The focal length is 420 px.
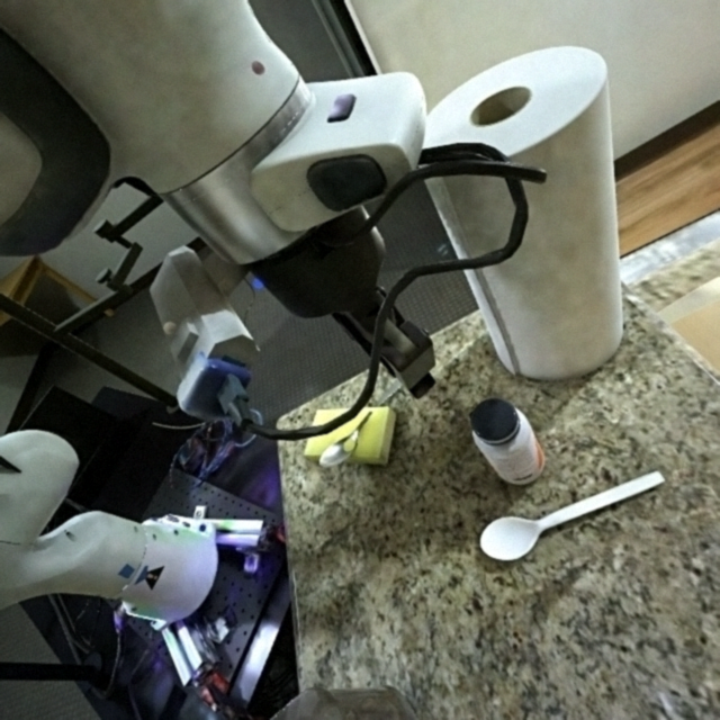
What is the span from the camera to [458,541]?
0.43m

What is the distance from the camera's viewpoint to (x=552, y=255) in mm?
329

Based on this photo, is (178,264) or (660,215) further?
(660,215)

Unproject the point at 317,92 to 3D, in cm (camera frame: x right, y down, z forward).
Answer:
(-2.0, -12.6, 20.1)

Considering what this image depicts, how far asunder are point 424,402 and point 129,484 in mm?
957

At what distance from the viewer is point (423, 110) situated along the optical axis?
18.9 cm

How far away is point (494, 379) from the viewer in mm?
508

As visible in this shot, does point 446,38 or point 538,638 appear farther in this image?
point 446,38

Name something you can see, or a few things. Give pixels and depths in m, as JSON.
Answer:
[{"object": "spoon", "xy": [493, 542], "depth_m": 0.405}]

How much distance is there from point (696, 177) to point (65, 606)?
2.47 meters

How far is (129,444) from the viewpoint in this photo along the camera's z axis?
1236 millimetres

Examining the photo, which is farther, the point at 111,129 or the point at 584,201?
the point at 584,201

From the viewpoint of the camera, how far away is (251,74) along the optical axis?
6.56 inches

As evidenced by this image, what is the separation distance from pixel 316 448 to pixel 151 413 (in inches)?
36.04

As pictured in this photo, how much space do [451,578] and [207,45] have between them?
1.451ft

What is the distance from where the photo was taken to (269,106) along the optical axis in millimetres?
171

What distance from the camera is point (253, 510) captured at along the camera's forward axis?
2.827 feet

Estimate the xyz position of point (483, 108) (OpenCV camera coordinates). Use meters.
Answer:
(0.093, -0.190, 0.321)
